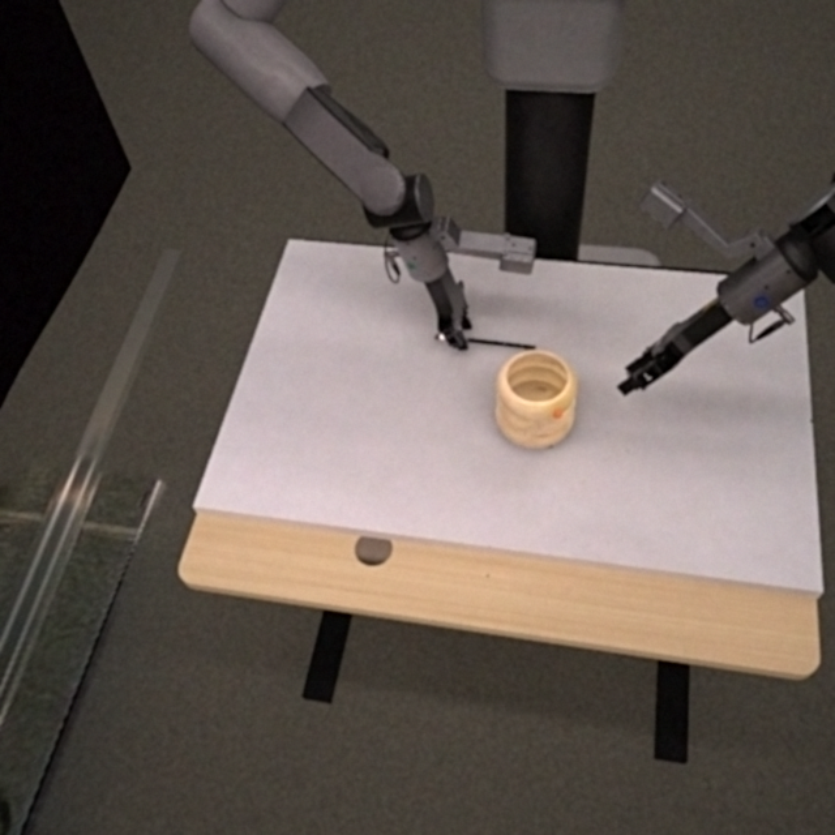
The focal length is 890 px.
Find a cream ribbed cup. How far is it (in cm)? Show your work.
Location: (534, 389)
Opposite edges: (536, 349), (536, 447)
Apparent size = 447 - 349 = 98 px
True size ≈ 12.9 cm
Depth = focal length × true size / apparent size = 890 × 12.9 / 98 = 117.2 cm
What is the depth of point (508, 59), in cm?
115.8
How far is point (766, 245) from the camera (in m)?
0.895
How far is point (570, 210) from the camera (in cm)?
139.8
